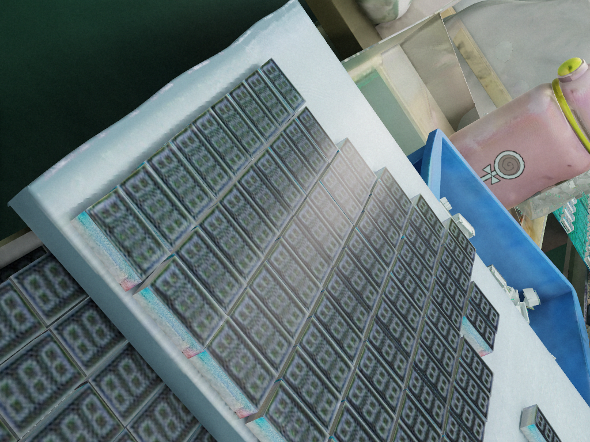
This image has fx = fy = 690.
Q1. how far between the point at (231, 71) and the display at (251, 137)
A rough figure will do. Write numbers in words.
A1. four centimetres

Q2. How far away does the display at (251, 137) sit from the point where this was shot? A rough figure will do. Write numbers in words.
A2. twenty-five centimetres

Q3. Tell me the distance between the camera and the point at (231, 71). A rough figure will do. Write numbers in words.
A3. twenty-seven centimetres

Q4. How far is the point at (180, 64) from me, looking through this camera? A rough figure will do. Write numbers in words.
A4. one hundred seventy-seven centimetres

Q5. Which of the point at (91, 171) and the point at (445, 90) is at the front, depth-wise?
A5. the point at (91, 171)

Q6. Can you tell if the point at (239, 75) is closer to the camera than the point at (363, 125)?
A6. yes

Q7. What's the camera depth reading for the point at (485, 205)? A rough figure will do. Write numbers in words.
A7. fifty-one centimetres

